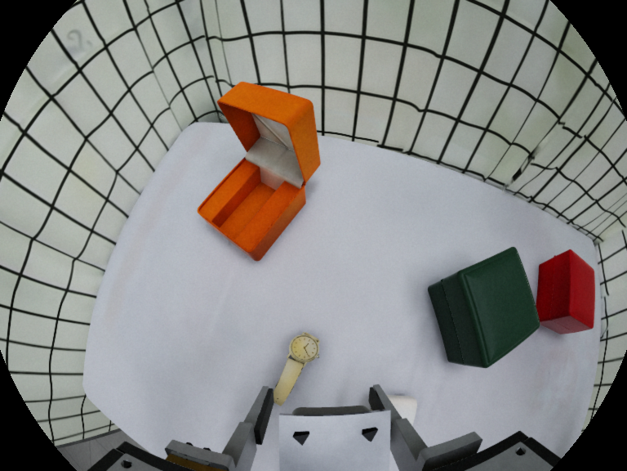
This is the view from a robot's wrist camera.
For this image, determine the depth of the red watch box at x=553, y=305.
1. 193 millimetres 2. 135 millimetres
1. 193 millimetres
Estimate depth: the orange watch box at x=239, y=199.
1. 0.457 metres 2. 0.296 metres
2. 0.296 metres
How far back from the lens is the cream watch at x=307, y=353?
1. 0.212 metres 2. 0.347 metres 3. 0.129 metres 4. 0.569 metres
1. 0.212 metres
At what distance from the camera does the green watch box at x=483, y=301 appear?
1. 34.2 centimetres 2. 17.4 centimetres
2. 17.4 centimetres
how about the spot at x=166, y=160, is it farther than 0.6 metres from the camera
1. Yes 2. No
2. No
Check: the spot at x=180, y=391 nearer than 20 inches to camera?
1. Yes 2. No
1. Yes
